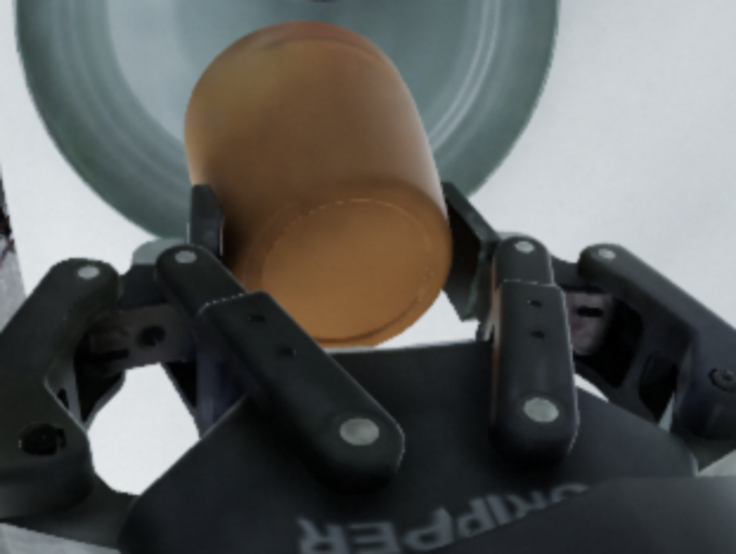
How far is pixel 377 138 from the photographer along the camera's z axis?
0.463 ft

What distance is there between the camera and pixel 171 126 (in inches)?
11.63

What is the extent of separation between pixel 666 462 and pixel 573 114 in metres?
0.297

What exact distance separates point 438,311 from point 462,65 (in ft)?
0.534

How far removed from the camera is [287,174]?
13.3 cm

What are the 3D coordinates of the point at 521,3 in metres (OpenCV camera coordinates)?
(0.081, -0.126, 0.285)

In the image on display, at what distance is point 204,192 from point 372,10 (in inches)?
6.82

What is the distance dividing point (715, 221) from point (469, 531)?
1.437ft

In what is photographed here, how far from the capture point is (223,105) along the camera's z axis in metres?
0.161

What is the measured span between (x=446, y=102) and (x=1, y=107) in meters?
0.231

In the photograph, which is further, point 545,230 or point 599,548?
point 545,230

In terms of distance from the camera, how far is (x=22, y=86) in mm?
270

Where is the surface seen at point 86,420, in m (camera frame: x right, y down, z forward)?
(-0.049, 0.028, 0.107)

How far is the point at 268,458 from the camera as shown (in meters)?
0.082

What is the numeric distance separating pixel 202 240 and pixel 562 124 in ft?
0.909

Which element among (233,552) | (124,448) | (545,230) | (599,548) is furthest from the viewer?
(124,448)

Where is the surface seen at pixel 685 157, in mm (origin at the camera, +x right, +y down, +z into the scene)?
(216, -65, 390)

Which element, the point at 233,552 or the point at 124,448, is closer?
the point at 233,552

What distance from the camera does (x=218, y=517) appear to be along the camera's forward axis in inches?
2.84

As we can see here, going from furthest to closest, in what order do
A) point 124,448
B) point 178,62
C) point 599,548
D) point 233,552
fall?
1. point 124,448
2. point 178,62
3. point 233,552
4. point 599,548

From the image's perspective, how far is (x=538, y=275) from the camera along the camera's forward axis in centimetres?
12.5

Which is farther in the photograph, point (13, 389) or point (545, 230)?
point (545, 230)

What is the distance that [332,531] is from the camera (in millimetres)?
73
